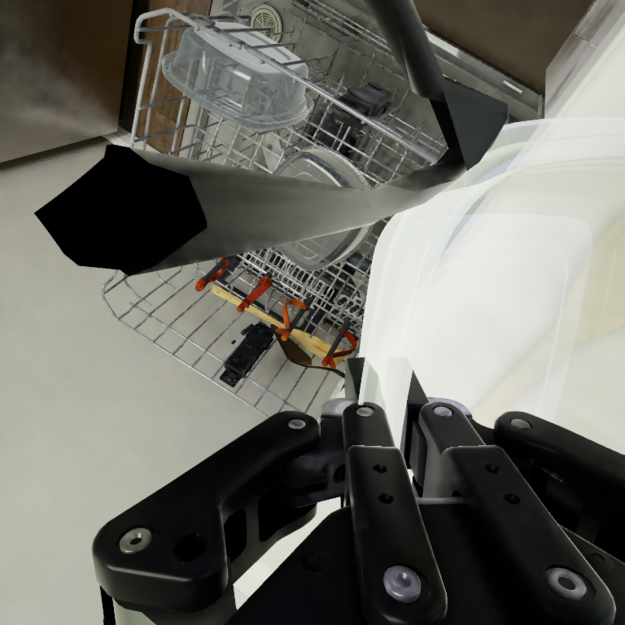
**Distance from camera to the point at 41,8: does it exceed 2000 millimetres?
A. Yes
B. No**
B. No

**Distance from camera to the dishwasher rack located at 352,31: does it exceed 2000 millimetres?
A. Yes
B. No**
B. No

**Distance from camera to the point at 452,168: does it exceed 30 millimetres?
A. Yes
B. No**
A. Yes

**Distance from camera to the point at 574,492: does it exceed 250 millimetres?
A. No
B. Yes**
A. No

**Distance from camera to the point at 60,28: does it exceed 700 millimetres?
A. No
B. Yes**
B. Yes

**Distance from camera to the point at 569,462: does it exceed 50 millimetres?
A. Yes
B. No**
A. Yes

